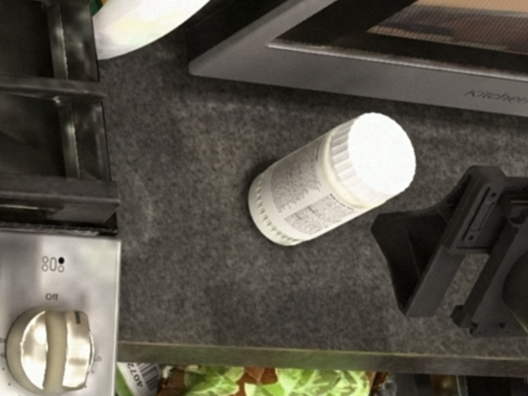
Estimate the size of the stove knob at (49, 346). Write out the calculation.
Real size ≈ 4.9 cm
Edges: (49, 304), (49, 395)
Apparent size = 395 - 304 = 91 px
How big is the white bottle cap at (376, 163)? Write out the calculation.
Real size ≈ 5.1 cm
Edges: (352, 119), (394, 195)
Apparent size = sqrt((394 - 352)^2 + (195 - 119)^2) = 87 px
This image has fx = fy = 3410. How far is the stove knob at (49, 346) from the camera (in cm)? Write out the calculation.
Distance = focal length * real size / apparent size = 3410 * 4.9 / 91 = 183.6 cm
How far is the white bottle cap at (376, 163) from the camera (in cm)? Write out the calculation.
Distance = focal length * real size / apparent size = 3410 * 5.1 / 87 = 199.9 cm
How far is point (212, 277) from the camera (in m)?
2.041
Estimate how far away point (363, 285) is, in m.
2.112
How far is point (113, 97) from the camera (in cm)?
203.8
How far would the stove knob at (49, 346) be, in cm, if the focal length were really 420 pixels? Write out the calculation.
Distance = focal length * real size / apparent size = 420 * 4.9 / 91 = 22.6 cm
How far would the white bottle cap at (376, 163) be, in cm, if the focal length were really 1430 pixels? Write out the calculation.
Distance = focal length * real size / apparent size = 1430 * 5.1 / 87 = 83.8 cm
